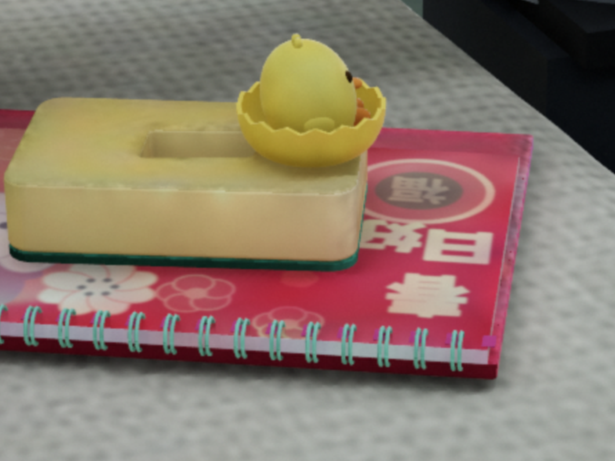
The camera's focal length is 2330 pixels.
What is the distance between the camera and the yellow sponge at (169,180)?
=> Approximately 727mm.
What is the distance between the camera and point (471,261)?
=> Approximately 735mm.
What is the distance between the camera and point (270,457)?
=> Approximately 656mm.
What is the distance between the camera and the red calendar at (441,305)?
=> Approximately 709mm.
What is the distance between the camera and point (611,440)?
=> Approximately 662mm.
